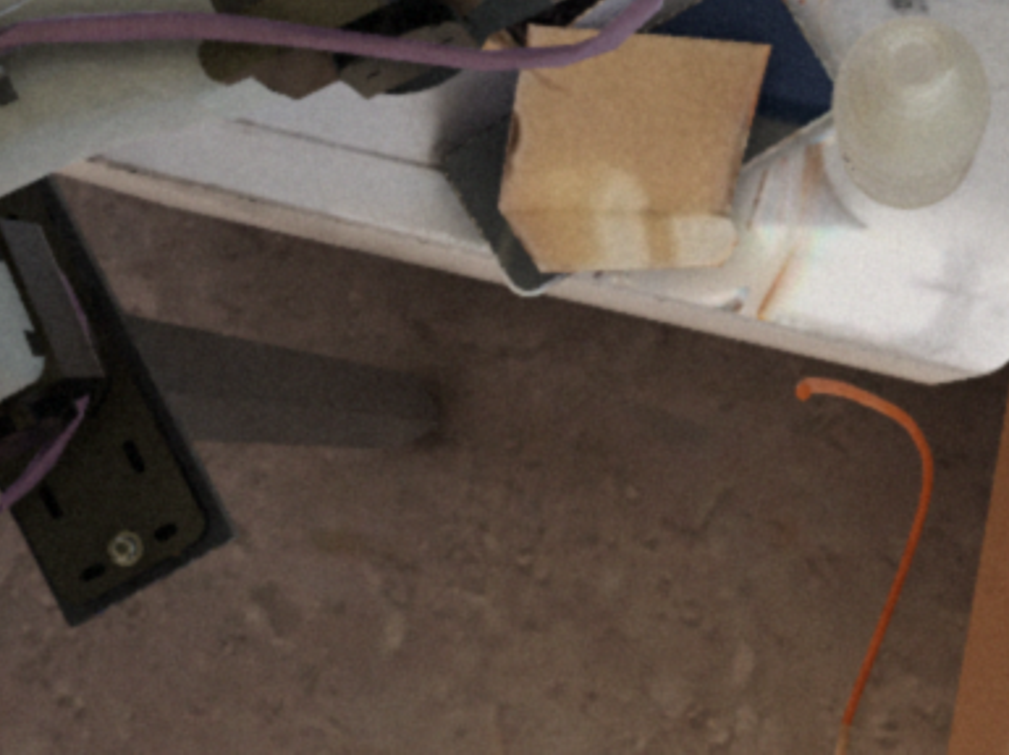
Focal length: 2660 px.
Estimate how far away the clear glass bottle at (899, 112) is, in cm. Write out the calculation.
Actual size ≈ 5.8 cm
Endpoints: (834, 112), (990, 112)
Size in pixels = 990 − 834 = 156 px
Depth = focal length × actual size ÷ size in pixels = 2660 × 5.8 ÷ 156 = 98.9 cm
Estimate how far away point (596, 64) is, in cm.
111.2
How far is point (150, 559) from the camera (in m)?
1.12
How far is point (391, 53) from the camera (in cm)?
67.7
